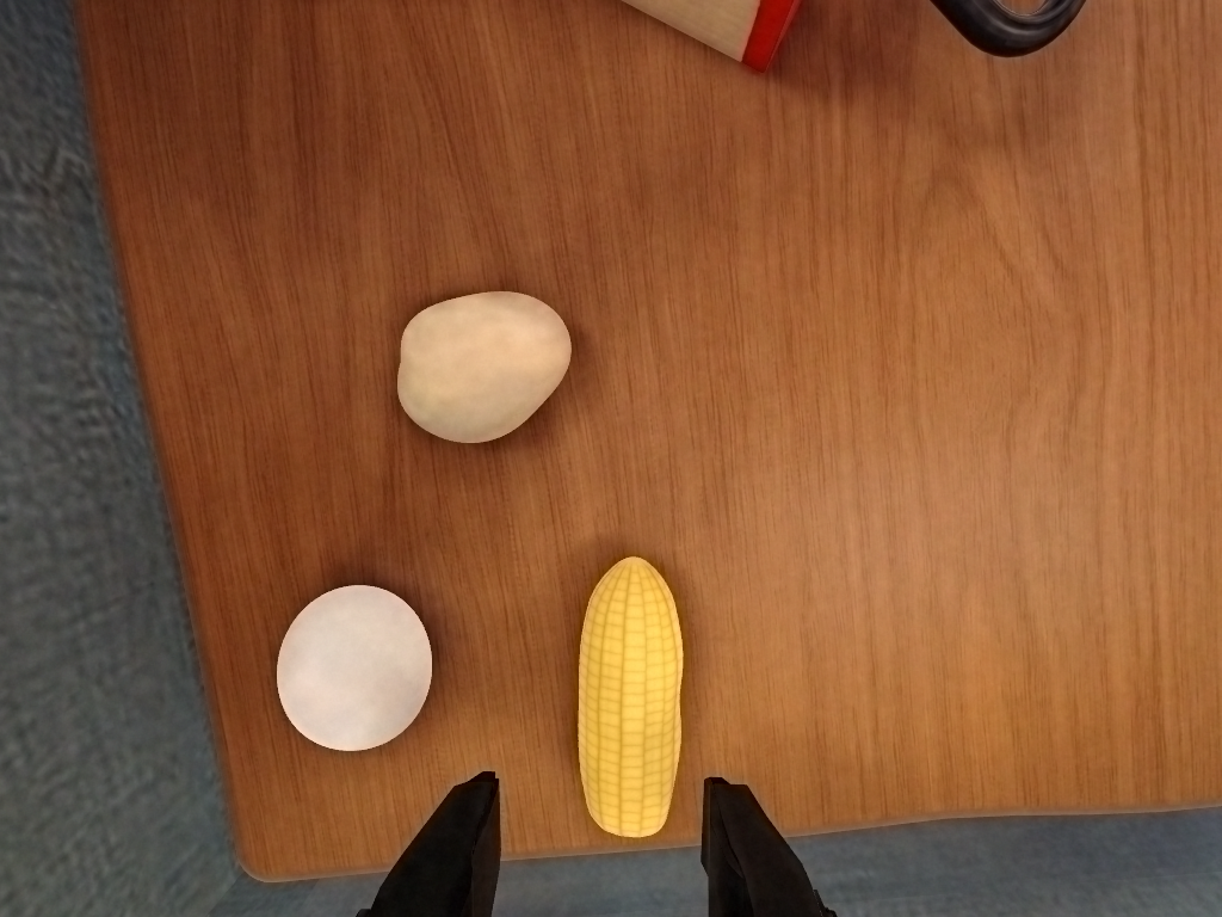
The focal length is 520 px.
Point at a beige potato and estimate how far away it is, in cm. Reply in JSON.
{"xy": [479, 391], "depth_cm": 14.4}
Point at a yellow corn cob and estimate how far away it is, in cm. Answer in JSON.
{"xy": [622, 705], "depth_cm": 14.9}
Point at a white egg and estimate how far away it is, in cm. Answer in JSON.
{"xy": [345, 662], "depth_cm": 14.4}
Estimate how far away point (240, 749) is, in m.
0.19
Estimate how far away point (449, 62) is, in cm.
16.8
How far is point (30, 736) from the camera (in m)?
0.14
